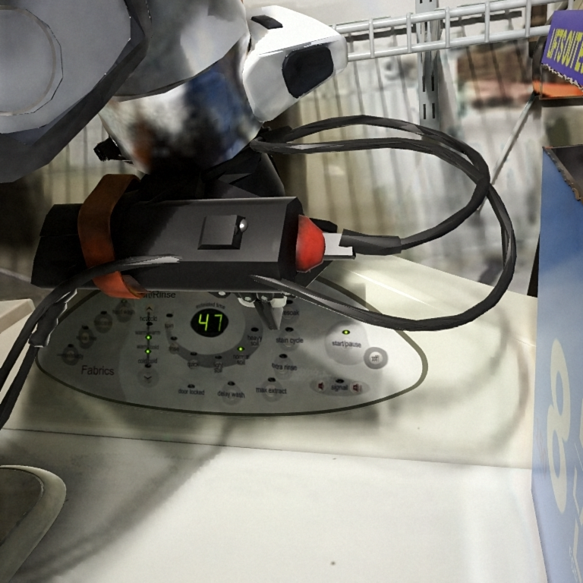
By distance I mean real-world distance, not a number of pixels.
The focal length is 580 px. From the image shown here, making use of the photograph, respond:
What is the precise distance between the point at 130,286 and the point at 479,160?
0.577 ft

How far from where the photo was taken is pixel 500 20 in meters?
0.665

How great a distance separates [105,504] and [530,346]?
1.121 ft

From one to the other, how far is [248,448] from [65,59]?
1.192ft

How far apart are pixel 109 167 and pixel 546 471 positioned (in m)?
0.706

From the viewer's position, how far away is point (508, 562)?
14.05 inches

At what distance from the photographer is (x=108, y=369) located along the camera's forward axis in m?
0.524

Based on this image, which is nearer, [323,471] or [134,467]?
[323,471]

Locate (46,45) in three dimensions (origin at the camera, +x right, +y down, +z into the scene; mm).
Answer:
(-78, -78, 185)

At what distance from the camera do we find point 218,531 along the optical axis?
16.13 inches

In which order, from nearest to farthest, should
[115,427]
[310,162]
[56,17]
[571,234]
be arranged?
[56,17] < [571,234] < [115,427] < [310,162]

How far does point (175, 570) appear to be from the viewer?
1.261ft

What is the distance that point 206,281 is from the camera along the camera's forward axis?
255 mm

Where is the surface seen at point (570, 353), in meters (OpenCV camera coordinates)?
(0.121, 0.027, 0.253)

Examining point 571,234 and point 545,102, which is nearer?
point 571,234

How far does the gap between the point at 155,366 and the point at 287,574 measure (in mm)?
215

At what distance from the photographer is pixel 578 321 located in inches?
9.28

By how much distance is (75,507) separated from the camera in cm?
45.0

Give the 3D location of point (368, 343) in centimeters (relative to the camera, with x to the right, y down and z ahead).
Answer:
(6.0, 4.1, 45.7)

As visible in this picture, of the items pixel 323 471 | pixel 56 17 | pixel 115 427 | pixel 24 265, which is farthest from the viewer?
pixel 24 265

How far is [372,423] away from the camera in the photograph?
455 millimetres

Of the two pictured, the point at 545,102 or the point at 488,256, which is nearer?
the point at 545,102

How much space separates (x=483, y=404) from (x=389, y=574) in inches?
5.57
